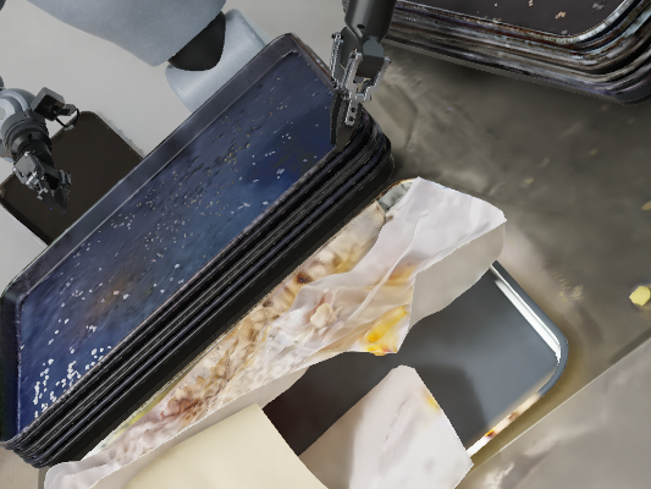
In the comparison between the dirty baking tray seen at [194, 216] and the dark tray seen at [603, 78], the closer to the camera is the dark tray.
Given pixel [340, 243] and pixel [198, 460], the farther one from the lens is pixel [340, 243].
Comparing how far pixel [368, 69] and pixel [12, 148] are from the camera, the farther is pixel [12, 148].
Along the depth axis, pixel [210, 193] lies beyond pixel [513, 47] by twenty-nine centimetres.
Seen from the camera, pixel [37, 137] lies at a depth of one hundred sixty-one centimetres.
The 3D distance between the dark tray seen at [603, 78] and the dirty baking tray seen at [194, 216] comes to fifty-eight centimetres.
